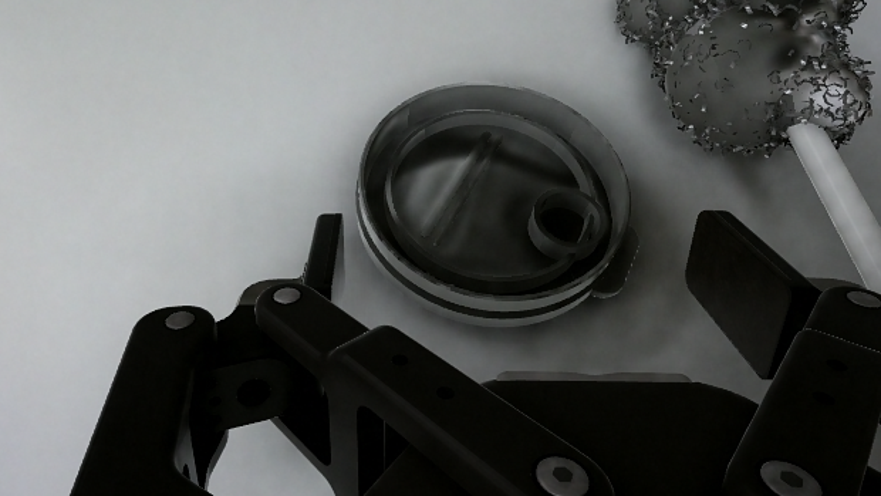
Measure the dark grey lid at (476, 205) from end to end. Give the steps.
Actual size ≈ 8.4 cm
Edge pixels: (358, 227), (627, 179)
Apparent size = √((627 - 358)² + (227 - 179)²) = 273 px
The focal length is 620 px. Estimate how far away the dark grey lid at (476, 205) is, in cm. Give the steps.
Distance = focal length × actual size / apparent size = 620 × 8.4 / 273 = 19.1 cm
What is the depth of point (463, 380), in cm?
8.7
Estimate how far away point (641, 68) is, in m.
0.240
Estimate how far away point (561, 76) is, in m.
0.238
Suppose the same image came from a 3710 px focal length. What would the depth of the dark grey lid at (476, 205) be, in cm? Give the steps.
Distance = focal length × actual size / apparent size = 3710 × 8.4 / 273 = 114.2 cm
